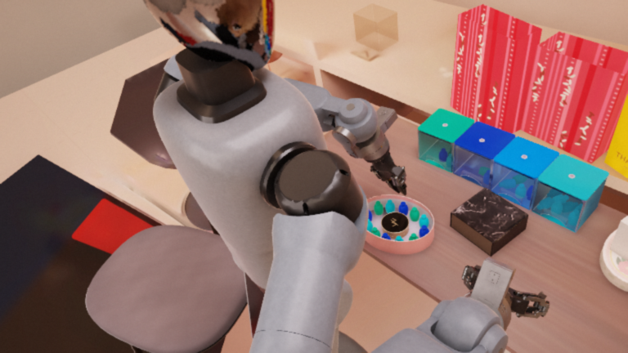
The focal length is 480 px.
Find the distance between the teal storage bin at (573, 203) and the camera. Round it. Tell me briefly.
Looks like 1.2 meters.
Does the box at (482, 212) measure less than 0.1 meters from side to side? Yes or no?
No
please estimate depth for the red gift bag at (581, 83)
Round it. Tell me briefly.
About 1.2 meters.
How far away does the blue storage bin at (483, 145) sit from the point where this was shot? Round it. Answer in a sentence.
Its depth is about 1.3 meters.
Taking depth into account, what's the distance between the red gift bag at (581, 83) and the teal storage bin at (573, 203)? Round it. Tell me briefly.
Roughly 0.3 meters.
